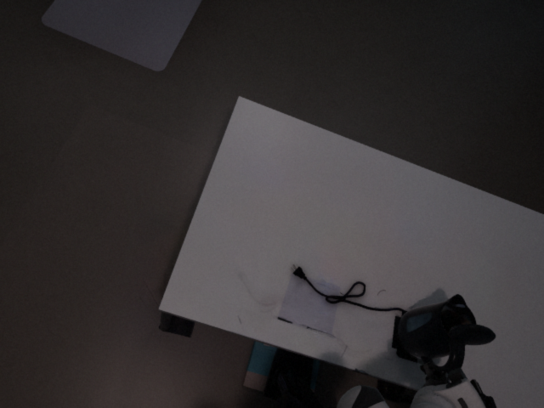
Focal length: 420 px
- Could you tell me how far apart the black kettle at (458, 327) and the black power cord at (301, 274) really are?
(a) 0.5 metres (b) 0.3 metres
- (a)
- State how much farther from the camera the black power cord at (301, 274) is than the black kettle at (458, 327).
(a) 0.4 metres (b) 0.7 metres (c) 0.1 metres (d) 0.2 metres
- (d)
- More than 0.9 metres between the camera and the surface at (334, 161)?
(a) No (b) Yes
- (b)
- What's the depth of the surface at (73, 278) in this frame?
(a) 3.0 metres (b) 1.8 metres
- (b)
